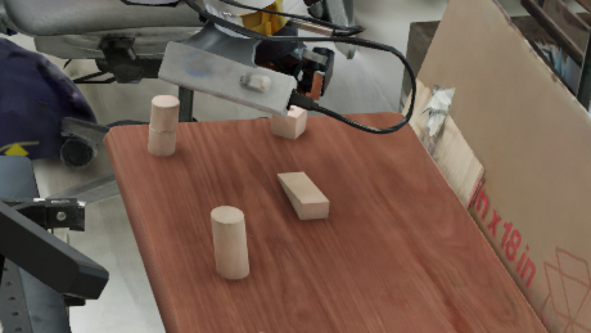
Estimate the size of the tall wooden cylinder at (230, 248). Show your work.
True size ≈ 6.9 cm
Edges: (226, 205), (234, 278)
Apparent size = √((234 - 226)² + (278 - 205)²) = 73 px
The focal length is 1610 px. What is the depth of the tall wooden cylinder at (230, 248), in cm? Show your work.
Distance = focal length × true size / apparent size = 1610 × 6.9 / 73 = 152.2 cm
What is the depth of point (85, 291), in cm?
106.9
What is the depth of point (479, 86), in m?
1.717
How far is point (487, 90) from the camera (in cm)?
169.8
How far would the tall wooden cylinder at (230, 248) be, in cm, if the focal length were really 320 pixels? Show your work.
Distance = focal length × true size / apparent size = 320 × 6.9 / 73 = 30.2 cm
